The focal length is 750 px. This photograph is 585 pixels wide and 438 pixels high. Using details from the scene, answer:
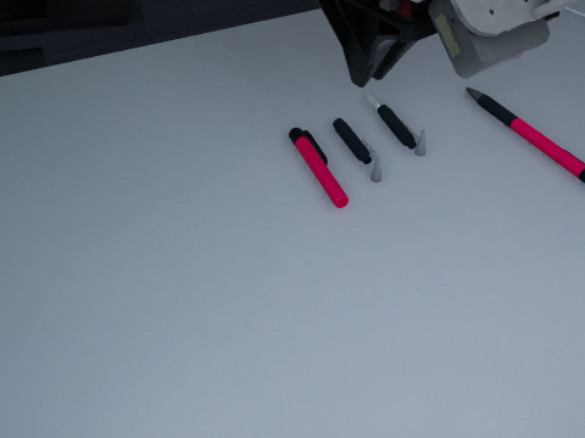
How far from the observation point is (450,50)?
0.34 m

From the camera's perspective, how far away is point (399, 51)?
457 millimetres

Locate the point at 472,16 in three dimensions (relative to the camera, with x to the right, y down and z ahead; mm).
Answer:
(78, -88, 322)

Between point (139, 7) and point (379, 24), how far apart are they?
1.027 ft

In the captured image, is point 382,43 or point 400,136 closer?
point 382,43

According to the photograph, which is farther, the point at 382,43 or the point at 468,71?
the point at 382,43

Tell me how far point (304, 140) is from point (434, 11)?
0.599ft

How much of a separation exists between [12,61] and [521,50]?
0.47m

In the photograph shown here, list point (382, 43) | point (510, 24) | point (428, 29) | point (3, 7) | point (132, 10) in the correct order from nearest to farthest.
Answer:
point (510, 24) → point (428, 29) → point (382, 43) → point (3, 7) → point (132, 10)

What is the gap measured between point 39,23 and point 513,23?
0.42 metres

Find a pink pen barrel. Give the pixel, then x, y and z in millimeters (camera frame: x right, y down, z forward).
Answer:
(336,197), at (28, -14, 472)

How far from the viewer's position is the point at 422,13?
0.37 m

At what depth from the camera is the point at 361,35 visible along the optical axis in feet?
1.48

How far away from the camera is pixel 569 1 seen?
1.070 feet

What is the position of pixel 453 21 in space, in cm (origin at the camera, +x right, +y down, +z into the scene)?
(7.3, -8.9, 33.4)

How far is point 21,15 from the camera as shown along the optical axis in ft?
2.03

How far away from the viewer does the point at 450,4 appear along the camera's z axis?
13.05 inches

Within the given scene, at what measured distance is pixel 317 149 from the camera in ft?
1.68
